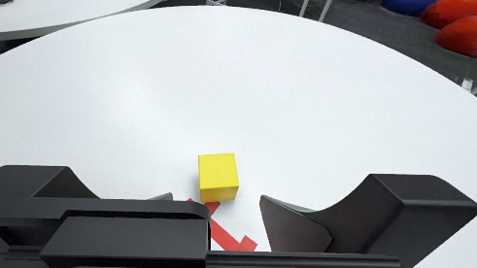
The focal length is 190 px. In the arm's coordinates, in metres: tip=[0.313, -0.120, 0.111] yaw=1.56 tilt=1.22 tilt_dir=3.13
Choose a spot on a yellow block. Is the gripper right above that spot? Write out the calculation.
Yellow block: at (215, 181)
Spot straight below the gripper: (213, 226)
Gap right in the image ≈ 0.000 m
Gap up in the image ≈ 0.041 m
Image right, in the arm's axes = (cos(yaw), sin(yaw)) = (cos(1.56), sin(1.56)) = (0.011, 1.000)
Image up, in the arm's axes = (-sin(yaw), cos(yaw)) = (-1.000, 0.011)
Move = gap right × image right + gap up × image up = 0.000 × (0.011, 1.000) + 0.041 × (-1.000, 0.011) = (-0.041, 0.000) m
New position = tip + move = (0.313, -0.120) + (-0.041, 0.000) = (0.272, -0.120) m
Distance to move = √((-0.041)² + 0.000²) = 0.041 m
Lined up (within 0.02 m)? 0.041 ≥ 0.02, so no
